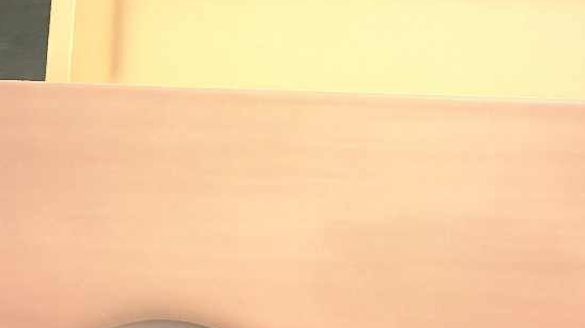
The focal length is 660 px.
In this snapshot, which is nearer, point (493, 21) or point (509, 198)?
point (509, 198)

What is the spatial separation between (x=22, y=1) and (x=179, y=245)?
1088 mm

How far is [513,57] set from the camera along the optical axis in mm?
310

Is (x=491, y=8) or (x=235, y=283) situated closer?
(x=235, y=283)

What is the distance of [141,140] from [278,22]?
13.2 cm

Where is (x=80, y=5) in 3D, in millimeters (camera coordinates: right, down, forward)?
(-88, -66, 273)

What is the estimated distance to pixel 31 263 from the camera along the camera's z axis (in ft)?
0.674

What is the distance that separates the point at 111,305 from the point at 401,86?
0.565 ft

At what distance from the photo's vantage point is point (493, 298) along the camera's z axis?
198 millimetres

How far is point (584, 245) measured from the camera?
0.198 metres

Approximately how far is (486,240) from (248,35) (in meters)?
0.166

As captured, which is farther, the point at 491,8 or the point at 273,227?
the point at 491,8

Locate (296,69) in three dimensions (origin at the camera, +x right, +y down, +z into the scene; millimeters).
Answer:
(2, -45, 314)

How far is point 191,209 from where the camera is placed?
8.05 inches

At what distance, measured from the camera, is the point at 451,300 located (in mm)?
199

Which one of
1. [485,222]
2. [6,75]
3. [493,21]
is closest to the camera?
[485,222]

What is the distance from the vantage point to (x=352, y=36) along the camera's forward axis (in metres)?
0.314

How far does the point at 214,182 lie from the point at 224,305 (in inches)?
1.48

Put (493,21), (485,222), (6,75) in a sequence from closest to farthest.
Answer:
(485,222)
(493,21)
(6,75)

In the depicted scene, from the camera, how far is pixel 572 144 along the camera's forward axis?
7.90 inches

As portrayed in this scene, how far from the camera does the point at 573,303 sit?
197 millimetres

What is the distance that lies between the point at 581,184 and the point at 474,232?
0.036 meters

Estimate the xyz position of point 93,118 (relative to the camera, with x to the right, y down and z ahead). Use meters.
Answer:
(-0.063, -0.014, 0.208)
